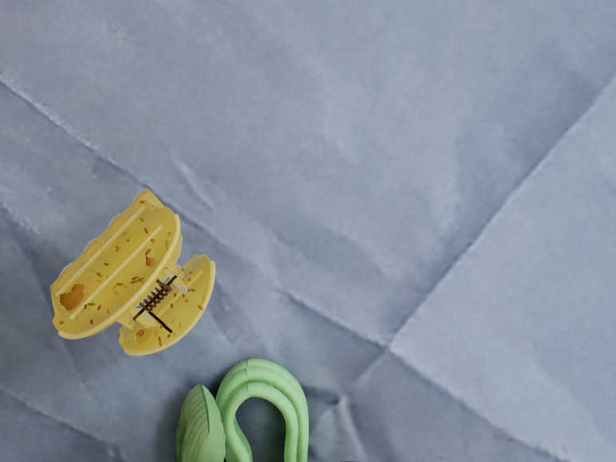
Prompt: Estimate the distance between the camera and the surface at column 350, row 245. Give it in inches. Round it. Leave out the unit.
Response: 7

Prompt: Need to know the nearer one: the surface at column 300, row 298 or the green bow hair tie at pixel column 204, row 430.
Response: green bow hair tie at pixel column 204, row 430

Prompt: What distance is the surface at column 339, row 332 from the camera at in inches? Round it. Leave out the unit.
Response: 7

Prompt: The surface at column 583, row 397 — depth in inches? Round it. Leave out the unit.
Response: 7

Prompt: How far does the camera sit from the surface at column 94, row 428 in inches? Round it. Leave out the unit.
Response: 7

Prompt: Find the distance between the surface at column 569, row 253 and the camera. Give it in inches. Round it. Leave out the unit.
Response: 6

